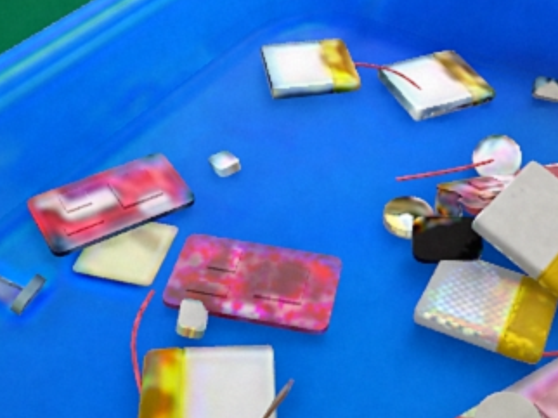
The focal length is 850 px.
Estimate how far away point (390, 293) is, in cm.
14.6
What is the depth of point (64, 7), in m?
0.24
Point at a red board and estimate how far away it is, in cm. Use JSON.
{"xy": [134, 207], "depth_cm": 15.9}
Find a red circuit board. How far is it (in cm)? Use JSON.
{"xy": [205, 266], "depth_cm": 14.8}
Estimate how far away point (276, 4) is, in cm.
21.4
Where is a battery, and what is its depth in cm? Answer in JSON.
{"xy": [191, 382], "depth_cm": 12.8}
